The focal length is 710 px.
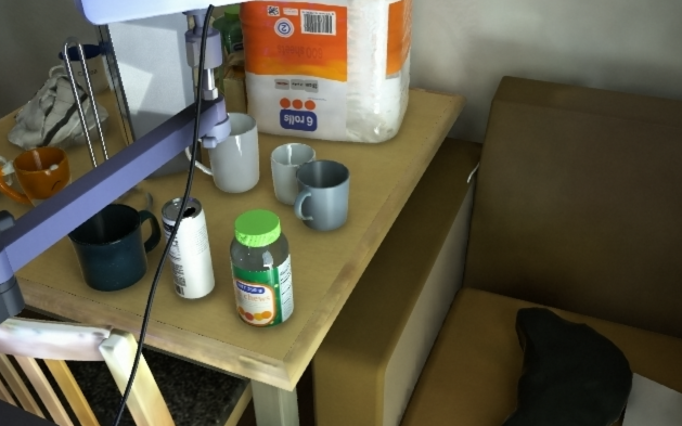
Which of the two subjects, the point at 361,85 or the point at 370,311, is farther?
the point at 361,85

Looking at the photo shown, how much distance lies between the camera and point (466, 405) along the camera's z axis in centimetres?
123.6

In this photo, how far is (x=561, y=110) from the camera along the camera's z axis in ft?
4.48

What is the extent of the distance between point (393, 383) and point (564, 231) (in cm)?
52.5

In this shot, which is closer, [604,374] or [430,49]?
[604,374]

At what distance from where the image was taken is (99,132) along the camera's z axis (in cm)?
115.4

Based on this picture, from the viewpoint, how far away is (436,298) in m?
1.32

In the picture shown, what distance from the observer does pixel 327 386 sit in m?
1.08

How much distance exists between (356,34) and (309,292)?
1.657 ft

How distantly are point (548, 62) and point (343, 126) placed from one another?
463 millimetres

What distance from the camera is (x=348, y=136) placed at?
1.40m

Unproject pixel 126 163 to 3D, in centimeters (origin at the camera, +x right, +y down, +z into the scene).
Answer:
(-15.6, -3.6, 51.4)

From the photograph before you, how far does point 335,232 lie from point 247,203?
0.18m

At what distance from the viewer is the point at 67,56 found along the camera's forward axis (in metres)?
1.05

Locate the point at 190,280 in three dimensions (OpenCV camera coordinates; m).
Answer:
(-0.214, 0.095, 1.005)

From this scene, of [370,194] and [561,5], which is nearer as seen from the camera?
[370,194]

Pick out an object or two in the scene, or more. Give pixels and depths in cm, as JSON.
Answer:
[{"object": "jar", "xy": [253, 276], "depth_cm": 92.8}, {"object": "gray blue mug", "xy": [329, 194], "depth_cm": 112.1}, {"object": "dark bag", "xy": [578, 387], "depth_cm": 119.0}, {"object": "tall white mug", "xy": [236, 170], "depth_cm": 122.7}, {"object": "dark green mug", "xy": [104, 254], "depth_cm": 100.9}]

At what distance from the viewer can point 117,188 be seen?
1.675ft
